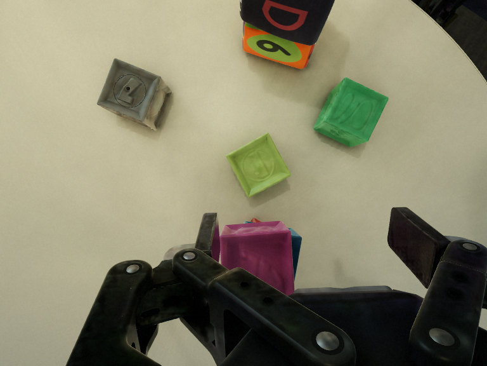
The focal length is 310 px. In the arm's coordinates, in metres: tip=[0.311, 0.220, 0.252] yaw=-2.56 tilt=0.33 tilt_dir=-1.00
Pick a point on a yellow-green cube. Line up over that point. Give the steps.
Yellow-green cube: at (263, 157)
Spot straight below the gripper: (267, 197)
Error right in the image ≈ -0.006 m
Error up in the image ≈ 0.047 m
Image right, in the arm's axes = (cos(yaw), sin(yaw)) = (cos(-2.56), sin(-2.56)) = (-0.836, -0.549)
Image up, in the arm's axes = (-sin(yaw), cos(yaw)) = (0.549, -0.836)
Move = error right * image right + error up * image up = -0.006 * (-0.836, -0.549) + 0.047 * (0.549, -0.836) = (0.031, -0.036) m
Target = tip + move = (0.311, 0.220) + (0.031, -0.036) = (0.342, 0.184) m
Length of the move = sqrt(0.031^2 + (-0.036)^2) = 0.048 m
Lined up before the move (within 0.02 m)? 0.048 >= 0.02, so no
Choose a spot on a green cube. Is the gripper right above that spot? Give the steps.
Green cube: at (354, 125)
Spot straight below the gripper: (267, 197)
Error right in the image ≈ 0.096 m
Error up in the image ≈ 0.079 m
Image right, in the arm's axes = (cos(yaw), sin(yaw)) = (cos(-2.56), sin(-2.56)) = (-0.836, -0.549)
Image up, in the arm's axes = (-sin(yaw), cos(yaw)) = (0.549, -0.836)
Move = error right * image right + error up * image up = 0.096 * (-0.836, -0.549) + 0.079 * (0.549, -0.836) = (-0.037, -0.119) m
Target = tip + move = (0.311, 0.220) + (-0.037, -0.119) = (0.274, 0.101) m
Length of the move = sqrt((-0.037)^2 + (-0.119)^2) = 0.125 m
Lined up (within 0.02 m)? 0.125 >= 0.02, so no
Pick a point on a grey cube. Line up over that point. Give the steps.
Grey cube: at (126, 97)
Spot straight below the gripper: (267, 197)
Error right in the image ≈ -0.156 m
Error up in the image ≈ 0.120 m
Image right, in the arm's axes = (cos(yaw), sin(yaw)) = (cos(-2.56), sin(-2.56)) = (-0.836, -0.549)
Image up, in the arm's axes = (-sin(yaw), cos(yaw)) = (0.549, -0.836)
Move = error right * image right + error up * image up = -0.156 * (-0.836, -0.549) + 0.120 * (0.549, -0.836) = (0.196, -0.015) m
Target = tip + move = (0.311, 0.220) + (0.196, -0.015) = (0.507, 0.205) m
Length of the move = sqrt(0.196^2 + (-0.015)^2) = 0.197 m
Lined up before the move (within 0.02 m)? 0.197 >= 0.02, so no
